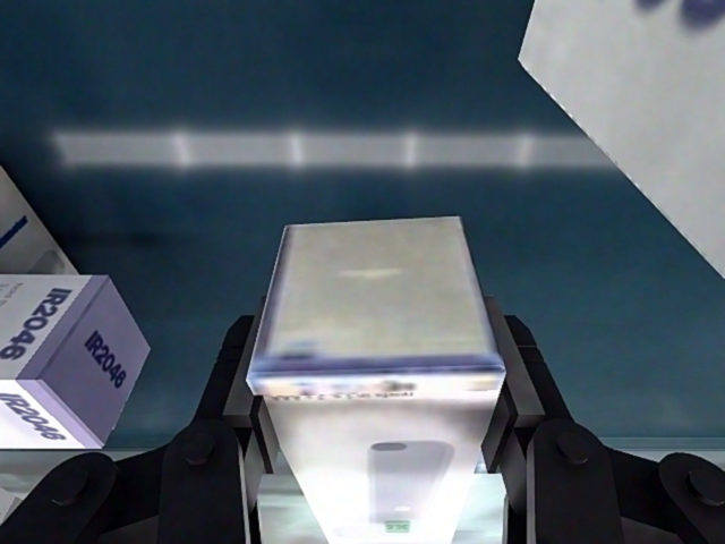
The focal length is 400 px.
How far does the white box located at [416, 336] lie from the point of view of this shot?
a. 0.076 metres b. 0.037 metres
a
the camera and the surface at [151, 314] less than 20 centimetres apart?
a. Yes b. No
b
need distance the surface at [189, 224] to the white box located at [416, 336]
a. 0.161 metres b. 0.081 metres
a
